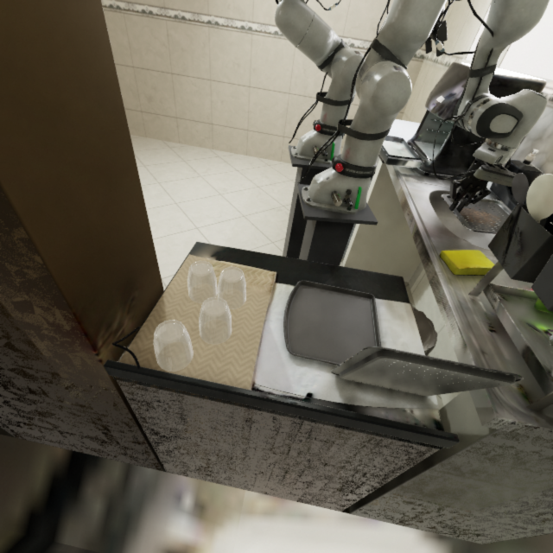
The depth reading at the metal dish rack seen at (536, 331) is 0.574 m.
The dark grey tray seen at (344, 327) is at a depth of 0.732 m.
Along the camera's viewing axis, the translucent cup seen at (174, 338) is 0.545 m out.
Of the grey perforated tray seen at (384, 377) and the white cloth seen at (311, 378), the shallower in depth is the grey perforated tray.
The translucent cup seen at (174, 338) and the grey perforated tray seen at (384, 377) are 0.403 m apart.
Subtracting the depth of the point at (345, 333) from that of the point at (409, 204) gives 0.297 m.
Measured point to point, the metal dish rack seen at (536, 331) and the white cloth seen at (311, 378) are 0.469 m apart.
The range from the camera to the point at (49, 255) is 0.386 m.
